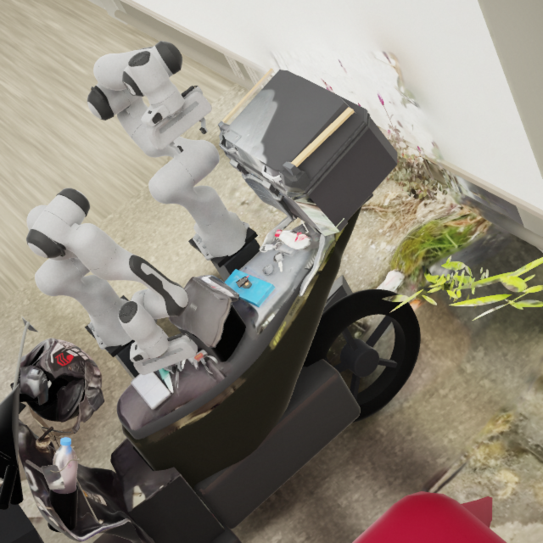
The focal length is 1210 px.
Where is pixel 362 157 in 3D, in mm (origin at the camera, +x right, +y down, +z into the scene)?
(267, -334, 3530)

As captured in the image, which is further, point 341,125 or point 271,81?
point 271,81

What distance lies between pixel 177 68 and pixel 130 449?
4.135 feet

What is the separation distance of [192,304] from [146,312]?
0.595 ft

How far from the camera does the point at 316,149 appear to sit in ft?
11.340

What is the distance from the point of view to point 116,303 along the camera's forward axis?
3.867 meters

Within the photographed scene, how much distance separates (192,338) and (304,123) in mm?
761

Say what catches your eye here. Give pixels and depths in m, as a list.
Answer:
- pale rectangular slab [153,398]: 3.704 m

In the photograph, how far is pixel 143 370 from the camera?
12.158ft

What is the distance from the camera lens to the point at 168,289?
11.695 ft

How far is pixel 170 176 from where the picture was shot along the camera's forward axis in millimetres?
3795

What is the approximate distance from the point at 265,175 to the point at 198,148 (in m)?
0.420

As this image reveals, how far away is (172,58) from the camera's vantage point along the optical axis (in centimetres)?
341.7

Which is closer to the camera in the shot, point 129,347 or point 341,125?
point 341,125

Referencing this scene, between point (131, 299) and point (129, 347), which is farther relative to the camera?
point (129, 347)

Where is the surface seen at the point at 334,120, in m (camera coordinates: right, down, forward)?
(0.180, -0.429, 3.436)

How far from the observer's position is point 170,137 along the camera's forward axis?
3.414 meters

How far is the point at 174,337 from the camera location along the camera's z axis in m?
3.634
